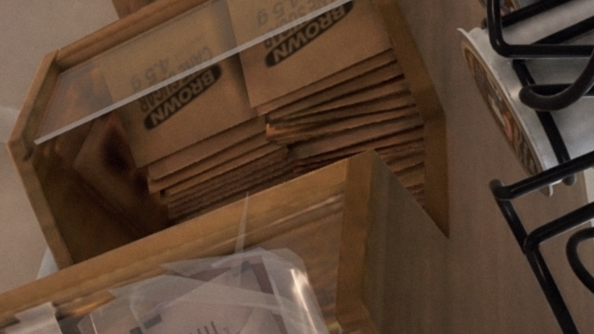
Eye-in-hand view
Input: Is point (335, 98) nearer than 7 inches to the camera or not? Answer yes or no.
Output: No
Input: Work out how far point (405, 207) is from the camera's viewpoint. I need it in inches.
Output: Approximately 11 inches.
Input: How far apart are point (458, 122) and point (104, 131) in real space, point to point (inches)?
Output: approx 6 inches
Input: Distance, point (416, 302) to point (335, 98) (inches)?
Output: The distance is about 5 inches.
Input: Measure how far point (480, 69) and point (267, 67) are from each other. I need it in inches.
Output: 5 inches or so.
